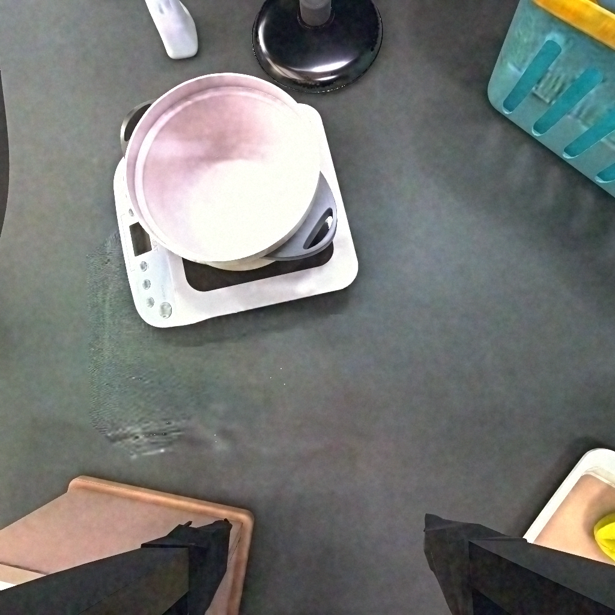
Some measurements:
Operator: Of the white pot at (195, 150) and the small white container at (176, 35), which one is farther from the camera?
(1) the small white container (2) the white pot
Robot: 1
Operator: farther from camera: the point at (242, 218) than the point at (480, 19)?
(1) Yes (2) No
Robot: 2
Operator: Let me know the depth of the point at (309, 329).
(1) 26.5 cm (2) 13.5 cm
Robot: 1
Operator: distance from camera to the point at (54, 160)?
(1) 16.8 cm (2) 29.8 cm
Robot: 2
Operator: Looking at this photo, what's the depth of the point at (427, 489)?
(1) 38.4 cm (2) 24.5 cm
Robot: 2
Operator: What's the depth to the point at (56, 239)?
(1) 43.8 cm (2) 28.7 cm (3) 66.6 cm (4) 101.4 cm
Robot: 2
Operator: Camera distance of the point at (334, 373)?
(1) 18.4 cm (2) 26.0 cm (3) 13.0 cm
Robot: 2
